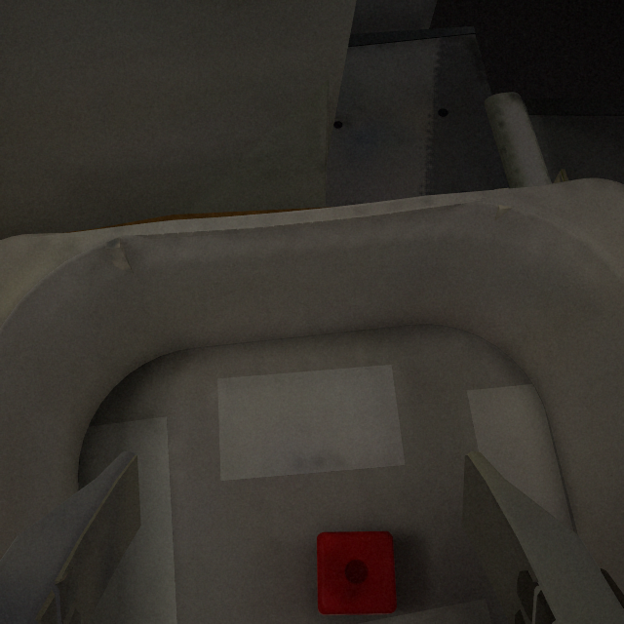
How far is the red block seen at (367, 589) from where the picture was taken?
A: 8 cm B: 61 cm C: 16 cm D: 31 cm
D
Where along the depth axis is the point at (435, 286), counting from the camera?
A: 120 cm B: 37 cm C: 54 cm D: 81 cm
B
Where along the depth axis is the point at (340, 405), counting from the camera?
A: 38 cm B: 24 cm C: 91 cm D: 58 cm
A
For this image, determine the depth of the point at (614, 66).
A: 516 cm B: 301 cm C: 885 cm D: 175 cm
D
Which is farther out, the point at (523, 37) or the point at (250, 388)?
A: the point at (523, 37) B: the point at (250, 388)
A
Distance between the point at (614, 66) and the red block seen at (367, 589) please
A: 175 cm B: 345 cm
A
